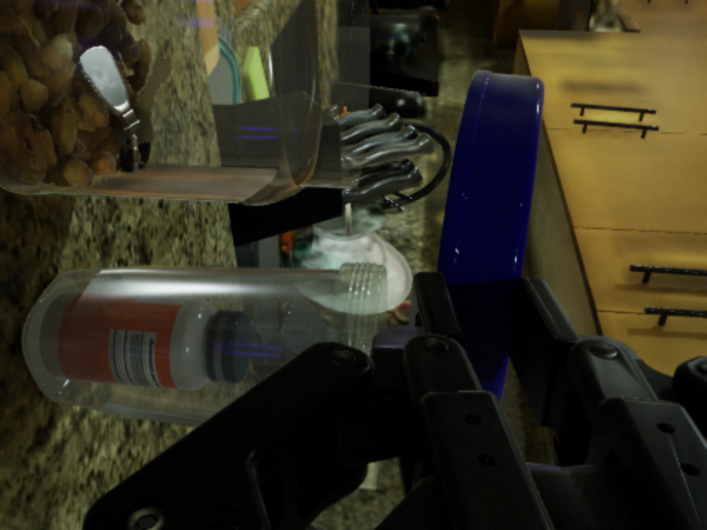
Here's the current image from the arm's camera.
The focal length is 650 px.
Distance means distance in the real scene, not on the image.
[INFO] Euclidean the spot at pixel column 194, row 446–the spot at pixel column 191, row 489: 1 cm
[INFO] depth of the spot at pixel column 18, row 423: 34 cm
[INFO] the spot at pixel column 51, row 505 distance from viewpoint: 38 cm
[INFO] the spot at pixel column 89, row 449 depth from viewpoint: 42 cm
[INFO] which farther the spot at pixel column 49, row 210 vs the spot at pixel column 599, row 449: the spot at pixel column 49, row 210
[INFO] viewer distance to the spot at pixel column 194, row 446: 9 cm
